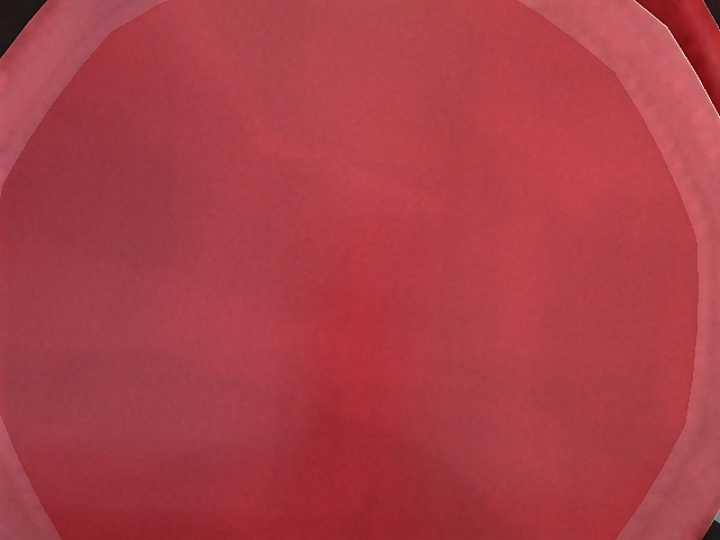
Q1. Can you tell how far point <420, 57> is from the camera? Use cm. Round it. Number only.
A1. 8

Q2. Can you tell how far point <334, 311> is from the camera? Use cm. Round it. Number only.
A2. 8

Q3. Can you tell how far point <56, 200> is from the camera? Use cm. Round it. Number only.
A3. 8

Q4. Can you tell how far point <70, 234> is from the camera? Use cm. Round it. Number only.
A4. 8

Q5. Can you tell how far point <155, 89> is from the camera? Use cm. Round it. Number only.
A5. 8

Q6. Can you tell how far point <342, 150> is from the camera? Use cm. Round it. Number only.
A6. 8

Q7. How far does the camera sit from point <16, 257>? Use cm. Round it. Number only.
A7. 8

